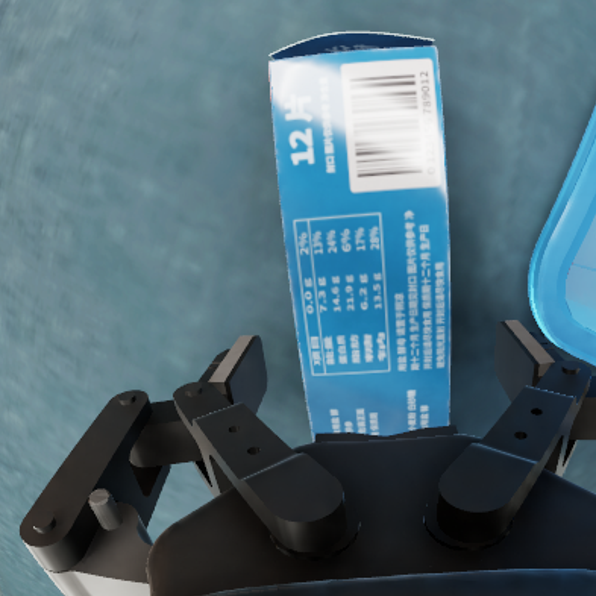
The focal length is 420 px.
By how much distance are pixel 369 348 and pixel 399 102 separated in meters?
0.072

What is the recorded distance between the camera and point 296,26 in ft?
0.467

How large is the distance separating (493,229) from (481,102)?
53 mm

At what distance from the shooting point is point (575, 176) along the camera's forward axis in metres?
0.136

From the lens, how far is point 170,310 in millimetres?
190

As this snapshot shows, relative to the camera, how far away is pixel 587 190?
0.140 meters

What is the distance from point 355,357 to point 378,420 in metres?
0.025

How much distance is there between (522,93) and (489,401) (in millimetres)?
141

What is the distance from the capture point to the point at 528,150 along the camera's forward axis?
0.143 m

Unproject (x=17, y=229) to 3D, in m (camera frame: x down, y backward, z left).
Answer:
(-0.033, -0.193, 0.156)

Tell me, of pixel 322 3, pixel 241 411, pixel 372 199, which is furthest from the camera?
pixel 322 3

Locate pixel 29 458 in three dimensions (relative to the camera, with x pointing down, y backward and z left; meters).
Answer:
(0.121, -0.252, 0.202)

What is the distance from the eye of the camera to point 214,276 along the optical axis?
0.181 metres

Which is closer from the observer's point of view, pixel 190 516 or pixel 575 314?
pixel 190 516

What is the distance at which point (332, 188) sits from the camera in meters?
0.111

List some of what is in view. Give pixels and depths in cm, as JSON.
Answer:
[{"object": "dark blue snack box", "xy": [385, 144], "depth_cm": 10.5}]

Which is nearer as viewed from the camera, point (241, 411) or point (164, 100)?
point (241, 411)

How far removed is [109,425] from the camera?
95mm
